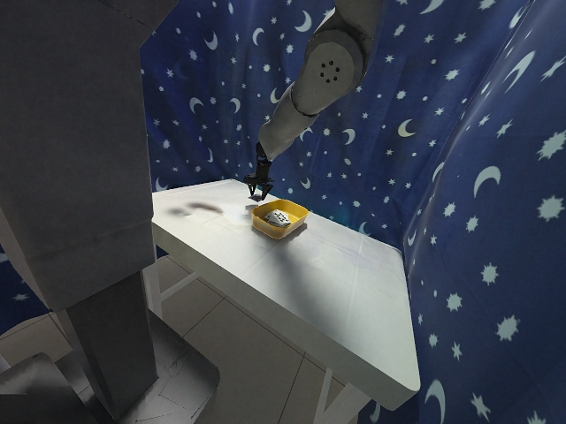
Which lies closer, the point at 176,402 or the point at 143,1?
the point at 143,1

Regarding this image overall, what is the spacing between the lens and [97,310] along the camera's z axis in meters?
0.356

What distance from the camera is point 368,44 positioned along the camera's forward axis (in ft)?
0.908

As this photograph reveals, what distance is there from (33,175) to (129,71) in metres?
0.171

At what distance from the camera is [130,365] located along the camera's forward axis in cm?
48.8

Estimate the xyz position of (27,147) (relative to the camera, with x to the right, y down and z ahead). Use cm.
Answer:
(-27.5, -6.9, 19.4)

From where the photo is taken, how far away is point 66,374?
586 mm

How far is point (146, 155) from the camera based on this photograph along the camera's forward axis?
0.980ft

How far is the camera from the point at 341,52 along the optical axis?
289 mm

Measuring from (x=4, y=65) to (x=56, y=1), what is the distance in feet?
0.263

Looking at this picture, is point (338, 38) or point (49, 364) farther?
point (49, 364)

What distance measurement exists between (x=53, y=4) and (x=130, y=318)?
0.542m

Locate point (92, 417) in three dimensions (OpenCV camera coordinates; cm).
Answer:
(-48.6, 52.4, 45.9)

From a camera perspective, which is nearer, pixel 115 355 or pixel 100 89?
pixel 100 89

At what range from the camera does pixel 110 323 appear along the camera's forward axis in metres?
0.390

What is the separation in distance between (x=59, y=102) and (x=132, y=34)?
123mm

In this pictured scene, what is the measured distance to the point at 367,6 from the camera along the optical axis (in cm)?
23.8
